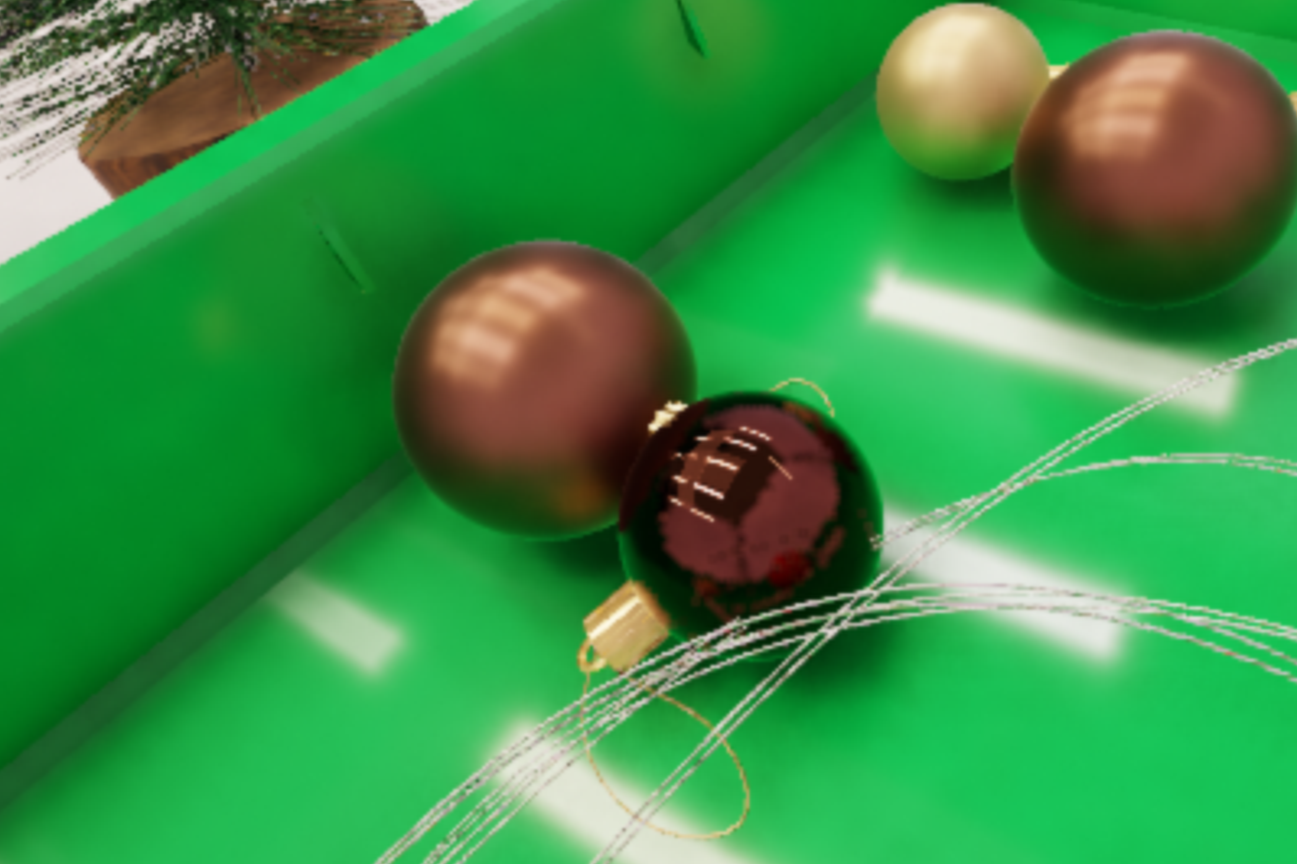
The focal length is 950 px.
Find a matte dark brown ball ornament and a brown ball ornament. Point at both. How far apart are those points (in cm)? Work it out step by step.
Matte dark brown ball ornament: at (516, 337), depth ≈ 11.0 cm
Brown ball ornament: at (1138, 184), depth ≈ 12.3 cm
Offset in the image plane ≈ 7.9 cm
Depth offset = 12.3 − 11.0 = 1.3 cm
Distance = √(offset in the image plane² + depth offset²) = √(7.9² + 1.3²) = 8.0 cm
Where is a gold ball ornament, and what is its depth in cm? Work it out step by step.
Location: (953, 60)
Edge pixels: (916, 168), (1003, 10)
Size in pixels = √((1003 − 916)² + (168 − 10)²) = 180 px
Physical size ≈ 3.0 cm
Depth = focal length × physical size / size in pixels = 950 × 3.0 / 180 = 15.8 cm
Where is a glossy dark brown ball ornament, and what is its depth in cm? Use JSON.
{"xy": [699, 493], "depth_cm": 10.0}
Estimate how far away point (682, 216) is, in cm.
17.9
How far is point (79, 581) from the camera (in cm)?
12.0
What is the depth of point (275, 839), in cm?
11.1
